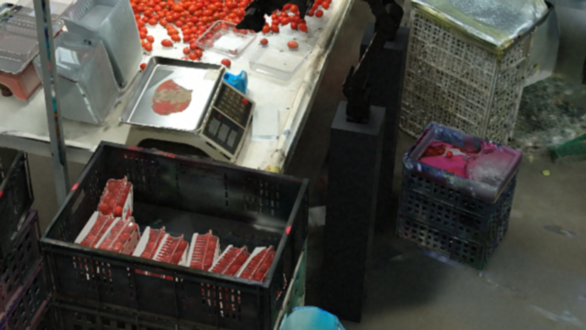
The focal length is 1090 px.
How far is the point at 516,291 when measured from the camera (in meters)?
3.847

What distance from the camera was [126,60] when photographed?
324.9 centimetres

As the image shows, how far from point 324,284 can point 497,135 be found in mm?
1118

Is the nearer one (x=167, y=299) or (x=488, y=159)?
(x=167, y=299)

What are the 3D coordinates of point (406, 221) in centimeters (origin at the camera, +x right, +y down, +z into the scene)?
(41.1, 20.5, 398.0)

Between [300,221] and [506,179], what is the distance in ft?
3.508

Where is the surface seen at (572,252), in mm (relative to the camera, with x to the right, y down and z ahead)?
(1025, 320, 4009)

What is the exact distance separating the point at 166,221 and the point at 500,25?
1.607 metres

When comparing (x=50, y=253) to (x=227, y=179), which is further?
(x=227, y=179)

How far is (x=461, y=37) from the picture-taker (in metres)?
4.062

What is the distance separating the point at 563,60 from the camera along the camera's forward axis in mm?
4970

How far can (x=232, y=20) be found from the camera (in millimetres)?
3577

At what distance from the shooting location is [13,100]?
3.263 m

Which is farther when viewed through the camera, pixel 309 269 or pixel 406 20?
pixel 406 20

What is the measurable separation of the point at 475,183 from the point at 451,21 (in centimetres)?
69.3

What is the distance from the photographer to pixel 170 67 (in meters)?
3.216

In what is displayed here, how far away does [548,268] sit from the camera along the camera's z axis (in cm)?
394.1
